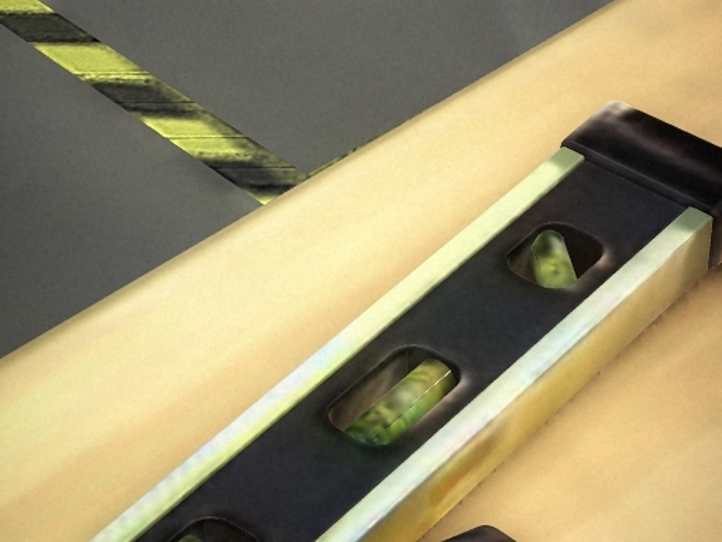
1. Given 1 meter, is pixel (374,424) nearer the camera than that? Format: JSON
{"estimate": true}
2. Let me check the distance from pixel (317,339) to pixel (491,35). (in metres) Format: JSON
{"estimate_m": 1.81}
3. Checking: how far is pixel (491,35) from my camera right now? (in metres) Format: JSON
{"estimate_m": 2.39}
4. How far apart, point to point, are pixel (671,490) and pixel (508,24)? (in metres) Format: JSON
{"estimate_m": 1.87}
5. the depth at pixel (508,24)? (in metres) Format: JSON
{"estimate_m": 2.40}
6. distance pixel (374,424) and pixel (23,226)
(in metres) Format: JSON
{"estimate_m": 1.67}
